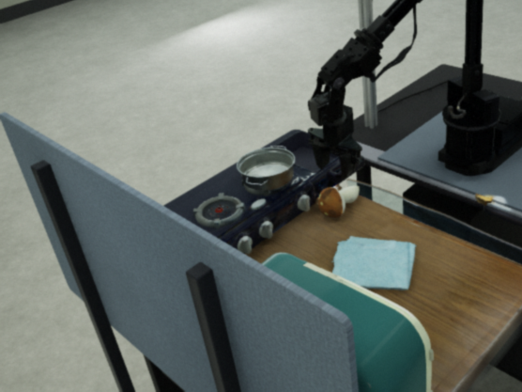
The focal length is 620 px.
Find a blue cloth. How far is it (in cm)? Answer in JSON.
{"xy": [372, 255], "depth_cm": 95.4}
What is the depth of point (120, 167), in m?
2.64
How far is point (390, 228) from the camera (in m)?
1.01
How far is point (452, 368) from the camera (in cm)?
76.6
